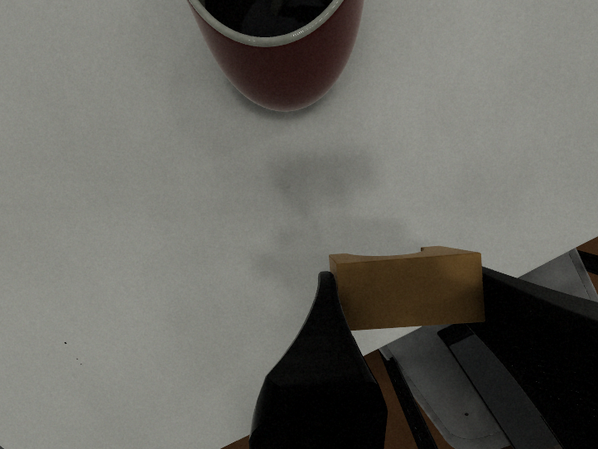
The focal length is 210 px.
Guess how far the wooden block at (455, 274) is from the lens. That's 8.8 centimeters.
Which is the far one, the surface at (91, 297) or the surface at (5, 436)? the surface at (5, 436)
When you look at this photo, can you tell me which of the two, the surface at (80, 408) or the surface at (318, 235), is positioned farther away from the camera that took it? The surface at (80, 408) is further.
